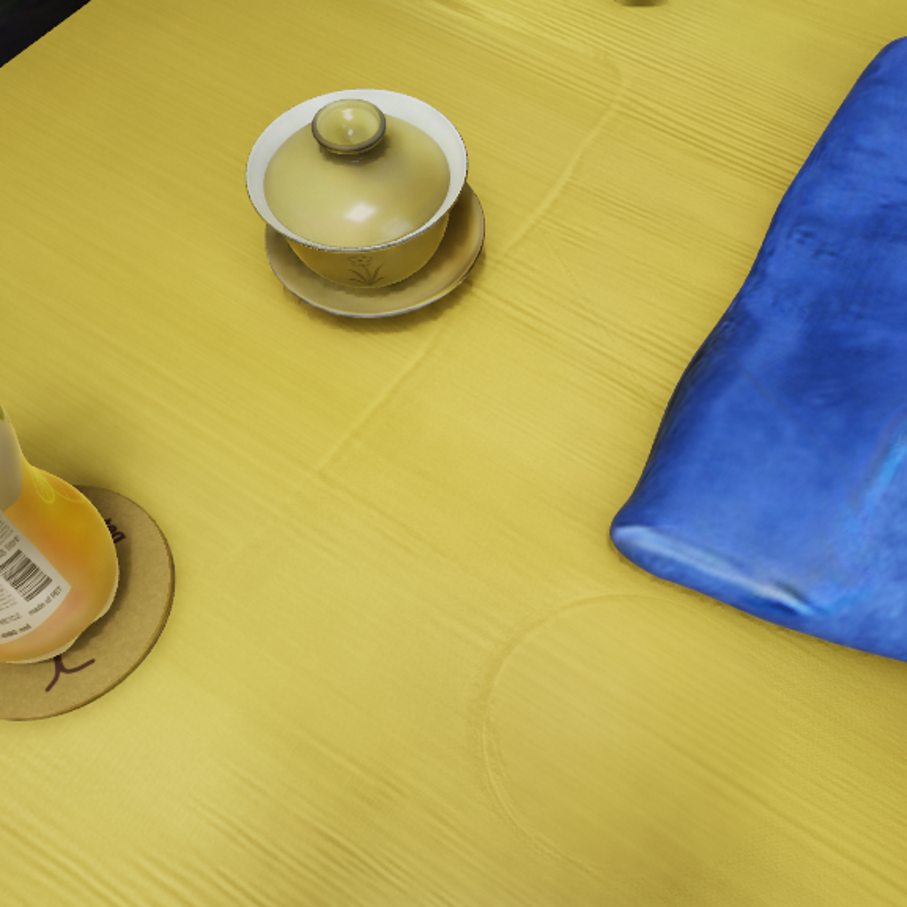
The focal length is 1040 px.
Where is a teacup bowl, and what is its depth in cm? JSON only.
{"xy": [362, 274], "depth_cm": 43.5}
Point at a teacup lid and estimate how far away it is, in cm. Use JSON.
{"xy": [328, 166], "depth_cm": 41.8}
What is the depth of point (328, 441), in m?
0.435
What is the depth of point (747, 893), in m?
0.348
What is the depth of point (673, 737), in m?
0.374
